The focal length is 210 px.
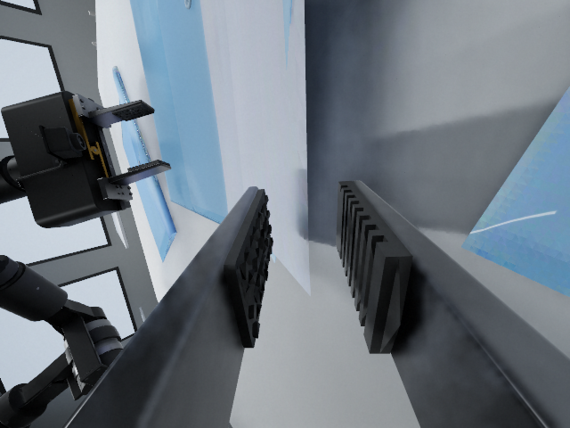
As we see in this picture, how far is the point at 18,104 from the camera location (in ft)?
0.78

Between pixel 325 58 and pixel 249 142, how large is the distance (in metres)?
0.05

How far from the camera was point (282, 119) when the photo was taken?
0.08m

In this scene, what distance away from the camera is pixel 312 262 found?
11.9cm

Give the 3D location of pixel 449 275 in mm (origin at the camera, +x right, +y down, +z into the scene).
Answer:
(22, 8, 28)

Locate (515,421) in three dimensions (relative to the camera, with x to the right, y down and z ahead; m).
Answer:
(0.018, 0.017, 0.017)

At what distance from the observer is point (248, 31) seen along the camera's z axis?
3.72 inches

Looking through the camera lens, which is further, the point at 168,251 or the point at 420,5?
the point at 168,251

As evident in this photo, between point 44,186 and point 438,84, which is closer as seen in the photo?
point 438,84

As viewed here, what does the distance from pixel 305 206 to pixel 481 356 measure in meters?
0.05

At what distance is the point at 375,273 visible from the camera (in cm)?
3.6

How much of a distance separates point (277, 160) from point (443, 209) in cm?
6.1

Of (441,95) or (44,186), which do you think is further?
(44,186)

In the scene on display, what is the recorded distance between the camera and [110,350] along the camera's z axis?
1.393ft

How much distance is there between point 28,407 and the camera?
38.0 cm

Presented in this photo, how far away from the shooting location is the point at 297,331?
14.5 cm

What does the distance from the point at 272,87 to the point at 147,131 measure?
1.131ft
